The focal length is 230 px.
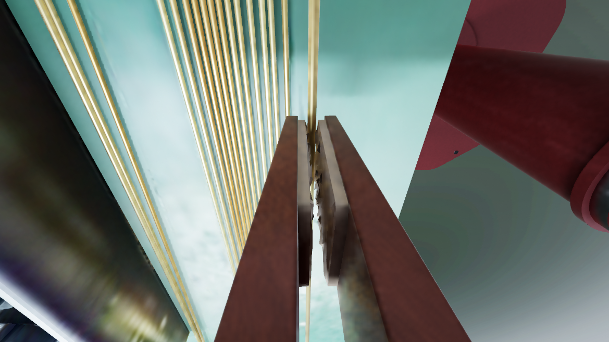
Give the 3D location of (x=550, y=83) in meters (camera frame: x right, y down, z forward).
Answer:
(0.253, -0.090, 0.234)

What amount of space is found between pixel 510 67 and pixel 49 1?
411mm

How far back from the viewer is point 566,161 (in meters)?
0.205

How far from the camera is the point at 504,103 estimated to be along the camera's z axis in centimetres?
27.0

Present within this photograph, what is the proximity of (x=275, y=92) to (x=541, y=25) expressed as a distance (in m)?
0.758

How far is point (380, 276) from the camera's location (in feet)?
0.077

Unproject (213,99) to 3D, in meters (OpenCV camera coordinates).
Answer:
(-0.044, -0.035, 0.110)

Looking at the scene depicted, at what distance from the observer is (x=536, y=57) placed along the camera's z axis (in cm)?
27.5

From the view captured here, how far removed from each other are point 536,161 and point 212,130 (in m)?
0.312

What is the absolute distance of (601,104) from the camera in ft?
0.624

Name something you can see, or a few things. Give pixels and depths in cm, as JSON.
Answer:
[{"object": "long brass rod", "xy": [70, 49], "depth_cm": 9.8}]

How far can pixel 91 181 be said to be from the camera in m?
0.127

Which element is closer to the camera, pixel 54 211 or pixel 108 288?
pixel 54 211

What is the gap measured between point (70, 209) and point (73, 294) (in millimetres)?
45

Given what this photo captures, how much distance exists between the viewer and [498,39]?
539 mm

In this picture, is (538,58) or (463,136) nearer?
(538,58)

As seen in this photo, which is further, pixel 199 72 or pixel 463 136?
pixel 463 136

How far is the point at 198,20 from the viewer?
0.093 meters
